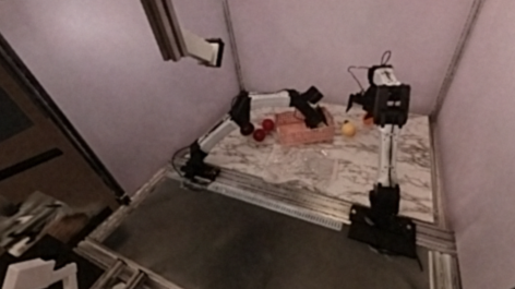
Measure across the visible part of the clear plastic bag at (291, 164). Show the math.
Physical span ≈ 32.4 cm
Edge pixels: (266, 161), (337, 170)
Span in pixels = √((337 - 266)² + (170 - 161)²) = 72 px
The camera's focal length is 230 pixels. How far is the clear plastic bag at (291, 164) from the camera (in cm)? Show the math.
Depth = focal length × physical span / span in pixels = 230 × 32.4 / 72 = 103.5 cm
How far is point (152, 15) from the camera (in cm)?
34.1
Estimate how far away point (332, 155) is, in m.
1.11
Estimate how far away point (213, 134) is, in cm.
101.3
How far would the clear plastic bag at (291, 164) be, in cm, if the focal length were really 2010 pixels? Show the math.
Depth = focal length × physical span / span in pixels = 2010 × 32.4 / 72 = 904.5 cm
